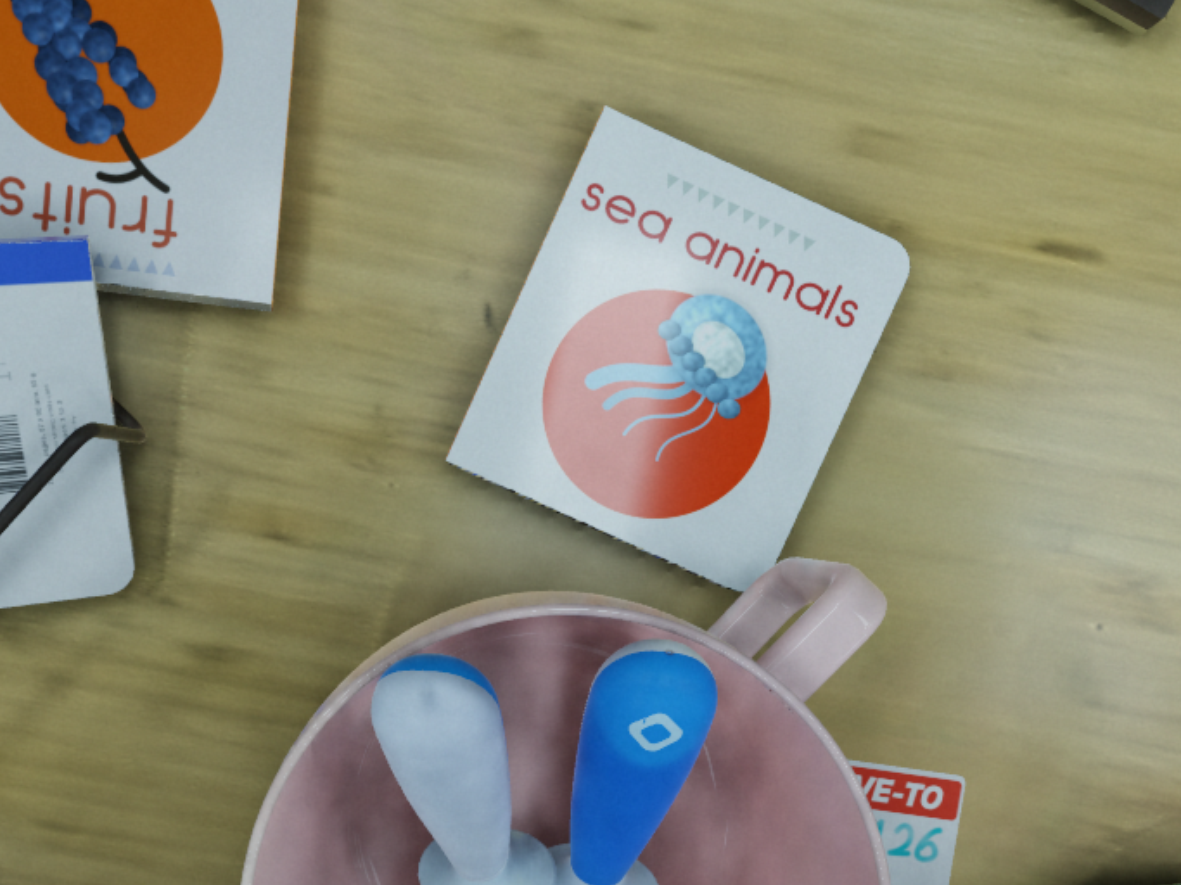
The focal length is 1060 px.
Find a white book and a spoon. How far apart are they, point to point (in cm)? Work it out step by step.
White book: pixel (666, 329), depth ≈ 27.2 cm
Spoon: pixel (626, 806), depth ≈ 21.2 cm
Offset in the image plane ≈ 11.0 cm
Depth offset = 27.2 - 21.2 = 6.0 cm
Straight-line distance = √(offset in the image plane² + depth offset²) = √(11.0² + 6.0²) = 12.5 cm
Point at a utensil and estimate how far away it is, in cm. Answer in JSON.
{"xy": [471, 808], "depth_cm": 20.4}
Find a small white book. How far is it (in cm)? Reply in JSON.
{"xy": [40, 97], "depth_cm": 26.1}
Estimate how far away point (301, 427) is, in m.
0.29
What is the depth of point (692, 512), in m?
0.27
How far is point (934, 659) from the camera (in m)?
0.29
